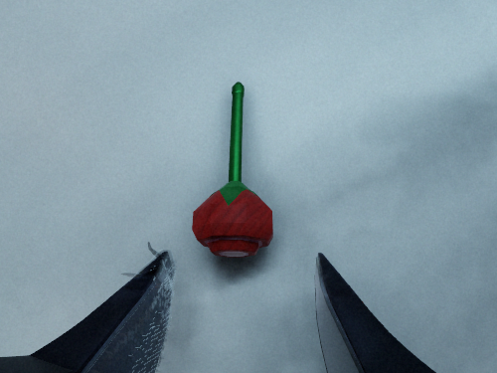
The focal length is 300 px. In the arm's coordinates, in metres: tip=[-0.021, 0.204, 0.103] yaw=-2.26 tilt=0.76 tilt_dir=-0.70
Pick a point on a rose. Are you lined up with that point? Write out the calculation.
Rose: pixel (250, 223)
Where the gripper would land if lowered vertically: (247, 265)
Offset right in the image ≈ 0.004 m
Offset up in the image ≈ 0.015 m
Image right, in the arm's axes = (cos(yaw), sin(yaw)) = (cos(-2.26), sin(-2.26)) = (-0.636, -0.772)
Image up, in the arm's axes = (-sin(yaw), cos(yaw)) = (0.772, -0.636)
Move = offset right × image right + offset up × image up = 0.004 × (-0.636, -0.772) + 0.015 × (0.772, -0.636) = (0.009, -0.013) m
Goal = tip + move = (-0.021, 0.204) + (0.009, -0.013) = (-0.012, 0.191) m
Length of the move = √(0.009² + (-0.013)²) = 0.016 m
Lined up (within 0.02 m)? 0.016 < 0.02, so yes
